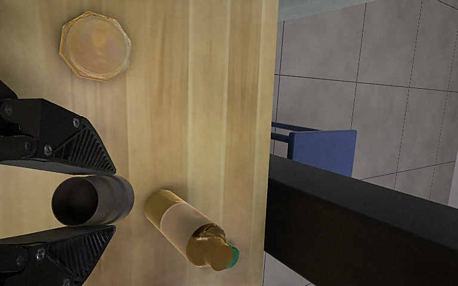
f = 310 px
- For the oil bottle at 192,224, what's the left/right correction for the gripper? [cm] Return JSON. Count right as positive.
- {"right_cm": 3.6}
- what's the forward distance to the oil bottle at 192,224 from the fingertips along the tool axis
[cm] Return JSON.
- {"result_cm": 13.3}
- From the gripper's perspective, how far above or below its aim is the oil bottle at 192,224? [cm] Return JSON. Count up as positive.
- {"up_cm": -2.6}
